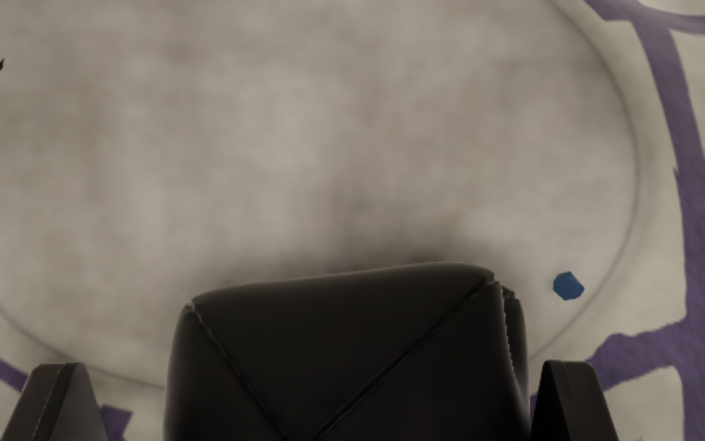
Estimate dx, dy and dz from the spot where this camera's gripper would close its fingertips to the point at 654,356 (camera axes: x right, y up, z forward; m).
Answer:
(0.050, 0.003, 0.001)

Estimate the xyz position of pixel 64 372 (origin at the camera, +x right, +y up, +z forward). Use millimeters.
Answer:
(-38, -20, 109)

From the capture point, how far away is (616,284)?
0.129m

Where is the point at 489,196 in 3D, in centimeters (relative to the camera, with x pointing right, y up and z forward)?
(1.9, 0.3, 11.8)

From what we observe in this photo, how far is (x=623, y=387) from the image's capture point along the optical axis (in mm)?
130

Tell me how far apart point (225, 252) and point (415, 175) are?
0.032 metres

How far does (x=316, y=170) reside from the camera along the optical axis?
11.5 centimetres

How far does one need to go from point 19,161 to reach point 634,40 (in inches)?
3.23

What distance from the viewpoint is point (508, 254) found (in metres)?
0.126

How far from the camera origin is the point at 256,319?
0.371 feet

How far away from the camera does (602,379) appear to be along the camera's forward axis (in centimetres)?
13.3

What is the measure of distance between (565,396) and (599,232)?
29 millimetres

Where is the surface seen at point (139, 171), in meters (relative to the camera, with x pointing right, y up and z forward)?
(-0.030, 0.007, 0.116)

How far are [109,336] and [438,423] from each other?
0.063 metres

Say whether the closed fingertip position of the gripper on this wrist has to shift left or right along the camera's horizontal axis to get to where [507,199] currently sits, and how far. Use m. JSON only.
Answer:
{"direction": "right", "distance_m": 0.027}

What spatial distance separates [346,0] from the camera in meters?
0.099

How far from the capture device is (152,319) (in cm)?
13.5

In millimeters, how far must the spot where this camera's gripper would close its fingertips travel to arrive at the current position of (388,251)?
22

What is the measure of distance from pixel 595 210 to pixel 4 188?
0.085 metres

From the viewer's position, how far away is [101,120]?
0.364 ft
